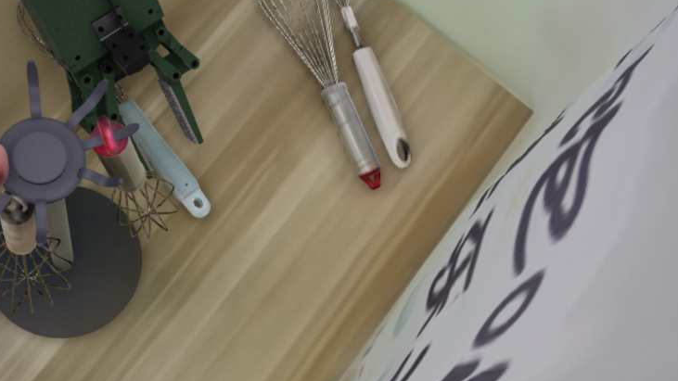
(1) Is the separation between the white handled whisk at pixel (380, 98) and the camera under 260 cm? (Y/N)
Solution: Y
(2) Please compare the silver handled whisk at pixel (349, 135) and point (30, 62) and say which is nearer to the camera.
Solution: Point (30, 62)
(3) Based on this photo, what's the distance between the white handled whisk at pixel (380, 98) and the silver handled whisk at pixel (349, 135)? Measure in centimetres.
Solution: ~5.0 cm
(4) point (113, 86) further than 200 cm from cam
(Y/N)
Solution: N
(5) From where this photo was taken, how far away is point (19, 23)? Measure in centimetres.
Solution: ~103.7 cm
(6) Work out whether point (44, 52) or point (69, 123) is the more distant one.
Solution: Point (44, 52)
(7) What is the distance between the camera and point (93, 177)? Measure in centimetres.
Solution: ~63.9 cm
